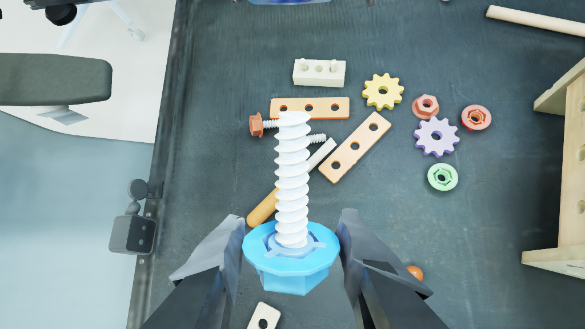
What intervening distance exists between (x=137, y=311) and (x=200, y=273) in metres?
0.386

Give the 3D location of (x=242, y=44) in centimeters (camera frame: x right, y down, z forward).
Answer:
(-7.8, -18.8, 50.4)

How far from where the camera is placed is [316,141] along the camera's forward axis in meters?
0.428

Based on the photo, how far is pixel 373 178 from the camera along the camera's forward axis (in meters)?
0.410

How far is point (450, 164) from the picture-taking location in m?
0.402

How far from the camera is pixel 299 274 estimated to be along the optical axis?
9.8 cm

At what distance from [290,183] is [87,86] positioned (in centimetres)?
62.1

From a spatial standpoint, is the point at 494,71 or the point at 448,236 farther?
the point at 494,71

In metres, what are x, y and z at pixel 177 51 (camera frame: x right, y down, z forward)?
(-0.186, -0.182, 0.519)

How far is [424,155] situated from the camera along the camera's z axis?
410mm

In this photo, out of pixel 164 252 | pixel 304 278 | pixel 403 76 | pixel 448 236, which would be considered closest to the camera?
pixel 304 278

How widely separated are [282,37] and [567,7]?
398 mm

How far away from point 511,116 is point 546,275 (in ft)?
0.626

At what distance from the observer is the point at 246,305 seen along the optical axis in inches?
15.15

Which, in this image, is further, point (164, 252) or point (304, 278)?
point (164, 252)

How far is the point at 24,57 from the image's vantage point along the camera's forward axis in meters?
0.623

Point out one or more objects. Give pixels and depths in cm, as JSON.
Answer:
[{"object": "blue headed toy bolt", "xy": [301, 264], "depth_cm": 10.1}, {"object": "yellow gear", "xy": [388, 101], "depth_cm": 42.9}, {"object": "orange strip", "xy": [317, 103], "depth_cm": 44.7}, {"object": "toy hammer", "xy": [552, 25], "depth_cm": 42.3}, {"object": "short cream block", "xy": [330, 71], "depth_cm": 45.5}, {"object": "purple gear", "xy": [444, 145], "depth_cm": 40.0}]

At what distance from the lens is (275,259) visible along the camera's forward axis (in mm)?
103
